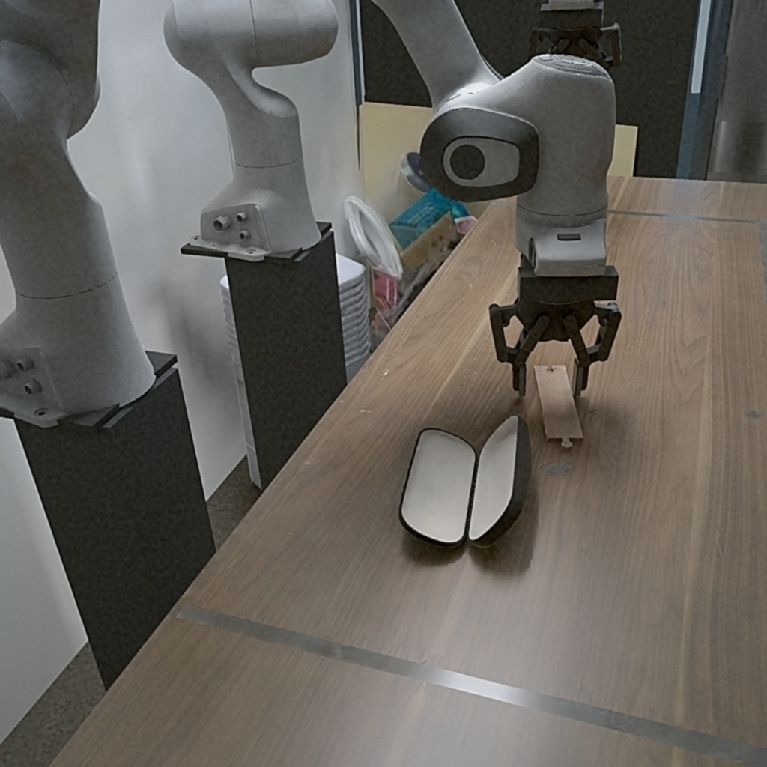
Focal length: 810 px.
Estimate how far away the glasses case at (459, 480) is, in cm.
75.9
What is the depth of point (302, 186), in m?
1.310
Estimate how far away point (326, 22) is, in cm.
118.5
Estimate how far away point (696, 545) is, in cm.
68.9
